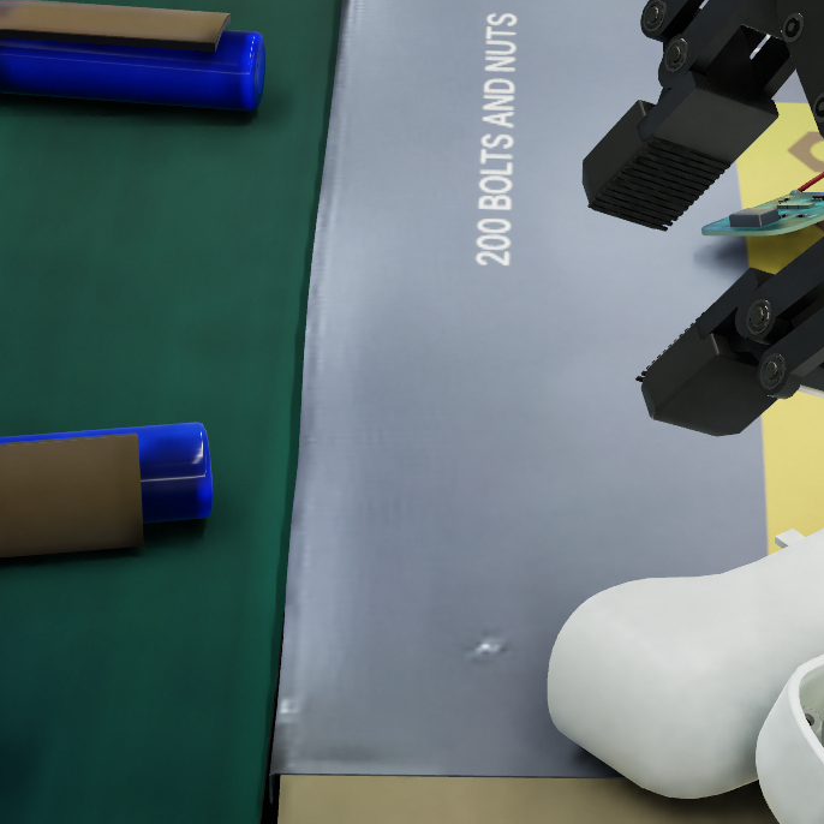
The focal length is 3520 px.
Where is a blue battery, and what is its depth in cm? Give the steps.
Position in the image: (73, 483)
Edge pixels: (99, 430), (108, 548)
Size in pixels = √((108 − 99)² + (548 − 430)²) = 118 px
Real size ≈ 2.2 cm
Distance from the camera = focal length × real size / size in pixels = 3520 × 2.2 / 118 = 65.6 cm
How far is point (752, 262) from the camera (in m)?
0.72
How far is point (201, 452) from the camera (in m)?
0.64
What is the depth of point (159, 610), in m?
0.63
